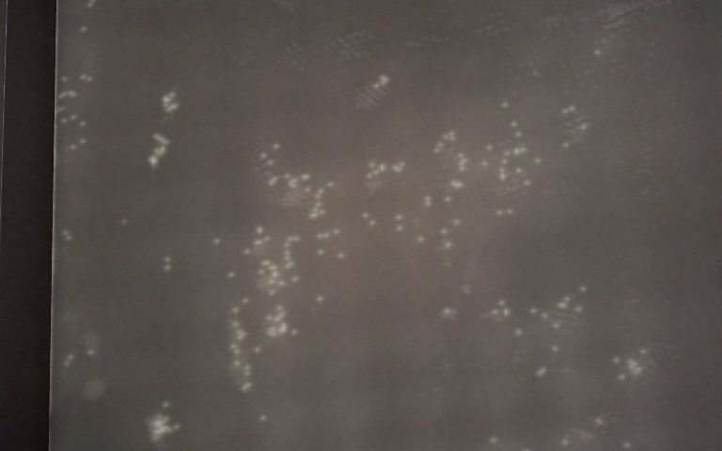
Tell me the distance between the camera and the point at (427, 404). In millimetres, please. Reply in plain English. Somewhere near 669 mm.
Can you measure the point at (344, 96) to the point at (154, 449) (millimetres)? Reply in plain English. It's about 111 mm.
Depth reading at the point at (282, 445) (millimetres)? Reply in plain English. It's about 666 mm away.
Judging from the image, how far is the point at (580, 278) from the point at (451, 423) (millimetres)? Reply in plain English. About 50 mm, straight-line.
